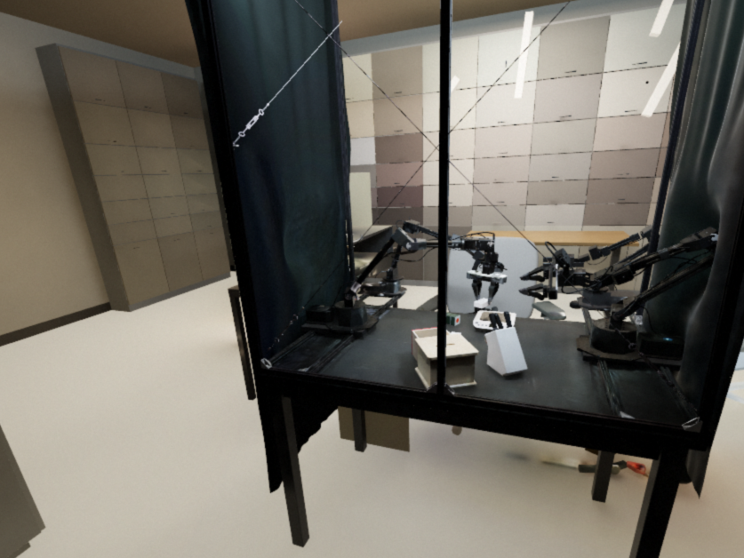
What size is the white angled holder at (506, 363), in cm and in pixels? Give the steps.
Physical span ≈ 14.3 cm
Edge pixels: (496, 329), (510, 374)
Apparent span = √((510 - 496)² + (374 - 329)²) = 47 px
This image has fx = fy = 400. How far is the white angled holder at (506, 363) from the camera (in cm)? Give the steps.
Distance from the camera = focal length · physical span / apparent span = 400 · 14.3 / 47 = 121.7 cm
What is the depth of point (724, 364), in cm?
87.3
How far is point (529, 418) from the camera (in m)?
1.035
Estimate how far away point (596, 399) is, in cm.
108.8
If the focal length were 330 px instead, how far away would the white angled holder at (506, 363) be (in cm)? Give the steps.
Distance from the camera = focal length · physical span / apparent span = 330 · 14.3 / 47 = 100.4 cm
